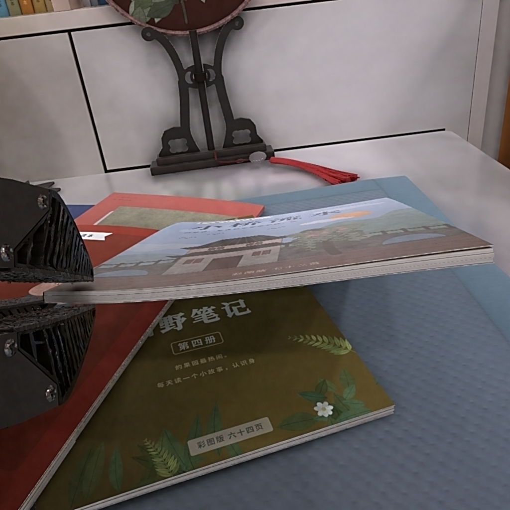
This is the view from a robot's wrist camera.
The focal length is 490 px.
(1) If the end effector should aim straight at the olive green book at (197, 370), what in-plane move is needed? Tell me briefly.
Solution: 3.2 centimetres right and 4.3 centimetres down, then it's aligned.
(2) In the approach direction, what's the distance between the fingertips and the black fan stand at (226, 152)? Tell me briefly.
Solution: The black fan stand at (226, 152) is 40.5 centimetres ahead.
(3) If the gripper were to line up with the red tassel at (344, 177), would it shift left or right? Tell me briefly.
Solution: Pretty sure it's right.
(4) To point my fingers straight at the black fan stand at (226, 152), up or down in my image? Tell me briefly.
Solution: It's up.
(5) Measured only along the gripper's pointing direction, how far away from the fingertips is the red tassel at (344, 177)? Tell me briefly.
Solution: 32.5 centimetres along the approach axis.
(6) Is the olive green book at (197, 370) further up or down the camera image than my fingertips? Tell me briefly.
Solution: The olive green book at (197, 370) is further down in the camera image.
